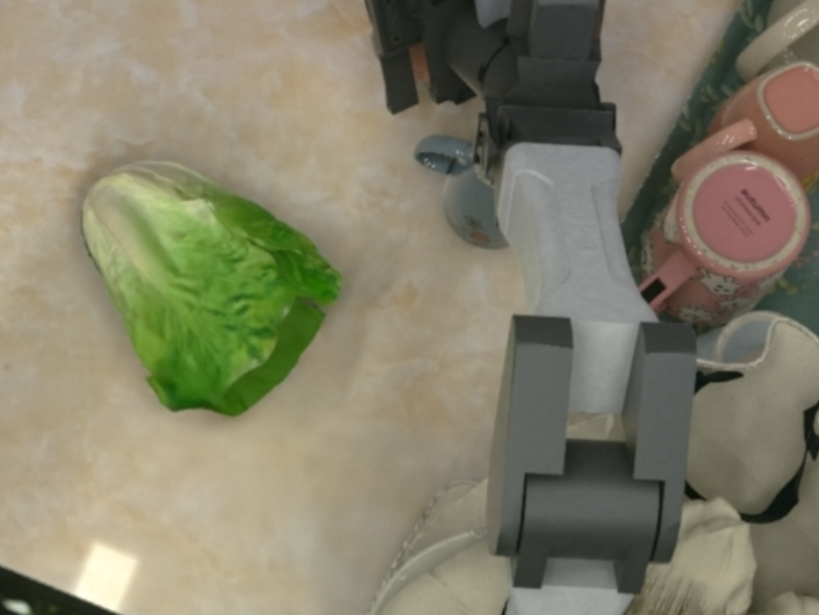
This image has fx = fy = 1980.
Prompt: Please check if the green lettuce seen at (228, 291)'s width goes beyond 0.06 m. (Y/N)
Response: Y

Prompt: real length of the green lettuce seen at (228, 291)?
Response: 0.18 m

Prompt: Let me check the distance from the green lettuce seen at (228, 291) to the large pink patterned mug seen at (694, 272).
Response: 0.30 m

